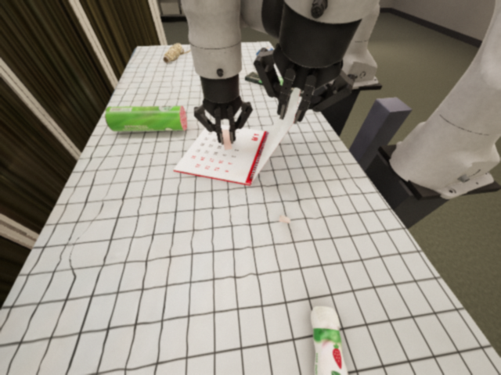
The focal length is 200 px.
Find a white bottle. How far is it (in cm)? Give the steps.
Location: (329, 334)
Edges: (313, 341), (341, 339)
Span in the image = √((341 − 313)² + (341 − 339)²) = 28 px
Physical span ≈ 3.5 cm
Depth = focal length × physical span / span in the image = 200 × 3.5 / 28 = 25.0 cm
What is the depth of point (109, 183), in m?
0.451
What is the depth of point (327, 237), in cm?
38.0
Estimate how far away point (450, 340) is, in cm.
28.5
